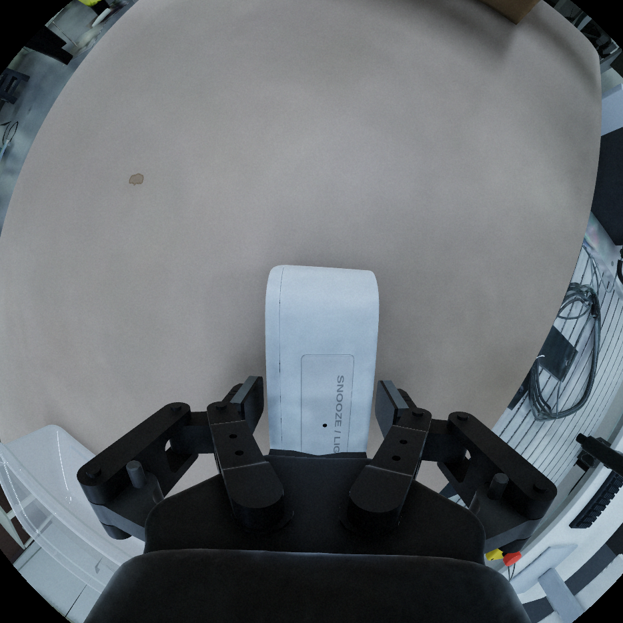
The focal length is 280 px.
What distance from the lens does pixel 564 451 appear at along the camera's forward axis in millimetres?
346

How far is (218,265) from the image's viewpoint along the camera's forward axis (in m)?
0.178

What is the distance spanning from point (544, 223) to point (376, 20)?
0.234 meters

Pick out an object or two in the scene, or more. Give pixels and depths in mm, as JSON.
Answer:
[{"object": "white clock", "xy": [305, 336], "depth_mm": 109}]

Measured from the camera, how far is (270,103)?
0.160 meters

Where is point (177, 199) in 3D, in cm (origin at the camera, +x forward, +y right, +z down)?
(17.3, -9.8, -8.2)

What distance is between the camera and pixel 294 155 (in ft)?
0.544

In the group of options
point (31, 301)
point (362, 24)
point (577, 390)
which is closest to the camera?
point (362, 24)

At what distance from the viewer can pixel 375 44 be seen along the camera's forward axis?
0.147 meters

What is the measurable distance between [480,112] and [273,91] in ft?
0.544

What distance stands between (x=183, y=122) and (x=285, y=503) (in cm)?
24.2

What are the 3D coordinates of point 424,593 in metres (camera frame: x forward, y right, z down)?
(0.015, 0.011, 0.028)

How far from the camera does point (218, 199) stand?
17.2 cm

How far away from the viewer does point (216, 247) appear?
0.579 feet

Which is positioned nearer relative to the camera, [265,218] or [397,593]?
[397,593]

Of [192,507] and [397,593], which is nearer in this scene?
[397,593]

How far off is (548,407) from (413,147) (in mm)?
427

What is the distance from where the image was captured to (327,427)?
11.5cm
